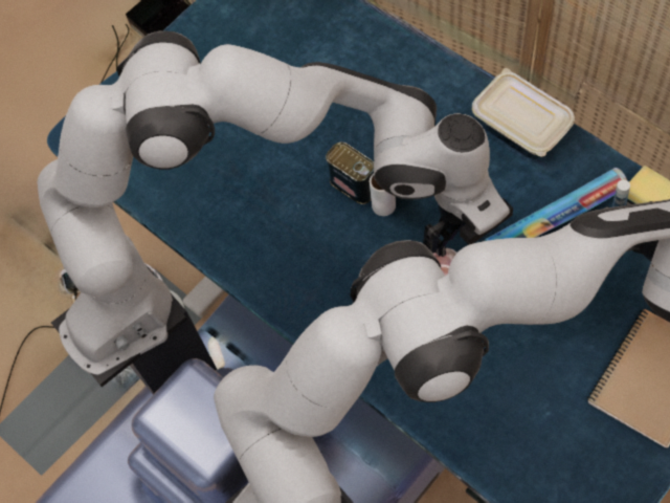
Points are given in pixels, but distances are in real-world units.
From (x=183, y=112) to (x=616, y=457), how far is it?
95.5 centimetres

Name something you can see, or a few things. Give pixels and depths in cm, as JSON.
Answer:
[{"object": "brown spiral notebook", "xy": [644, 385], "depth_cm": 186.3}]

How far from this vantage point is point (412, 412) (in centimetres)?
188.8

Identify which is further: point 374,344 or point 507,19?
point 507,19

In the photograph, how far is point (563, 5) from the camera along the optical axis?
2514 millimetres

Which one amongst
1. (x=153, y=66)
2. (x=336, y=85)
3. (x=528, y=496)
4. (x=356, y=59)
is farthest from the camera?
(x=356, y=59)

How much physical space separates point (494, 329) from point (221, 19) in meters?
0.940

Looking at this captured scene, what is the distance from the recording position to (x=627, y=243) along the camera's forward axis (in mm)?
1349

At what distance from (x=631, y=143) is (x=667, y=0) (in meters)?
0.521

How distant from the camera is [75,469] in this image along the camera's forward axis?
2.247 m

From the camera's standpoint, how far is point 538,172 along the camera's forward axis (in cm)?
208.9

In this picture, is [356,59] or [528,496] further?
[356,59]

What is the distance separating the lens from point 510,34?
8.928 feet

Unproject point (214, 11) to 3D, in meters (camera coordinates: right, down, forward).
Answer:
(-0.270, -0.536, 2.352)

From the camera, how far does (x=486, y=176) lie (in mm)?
1679

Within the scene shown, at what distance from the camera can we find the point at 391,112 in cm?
165.7

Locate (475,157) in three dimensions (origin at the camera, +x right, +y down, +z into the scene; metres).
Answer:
(0.211, -0.140, 1.590)

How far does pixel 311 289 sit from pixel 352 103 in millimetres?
482
